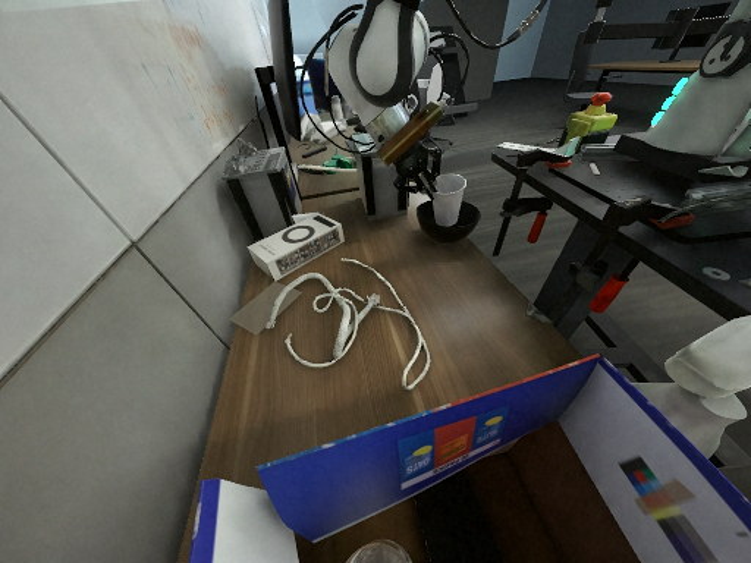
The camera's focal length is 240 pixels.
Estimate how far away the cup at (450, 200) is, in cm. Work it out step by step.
True size ≈ 7.1 cm
Endpoints: (433, 200), (462, 200)
Size in pixels = 462 − 433 = 29 px
Depth = focal length × true size / size in pixels = 240 × 7.1 / 29 = 58.8 cm
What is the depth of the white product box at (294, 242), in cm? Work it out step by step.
True size ≈ 24.0 cm
Endpoints: (256, 264), (333, 220)
Size in pixels = √((333 − 256)² + (264 − 220)²) = 89 px
Depth = focal length × true size / size in pixels = 240 × 24.0 / 89 = 64.7 cm
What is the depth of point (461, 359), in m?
0.42
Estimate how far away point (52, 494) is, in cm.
20.9
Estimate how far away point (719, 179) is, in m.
0.34
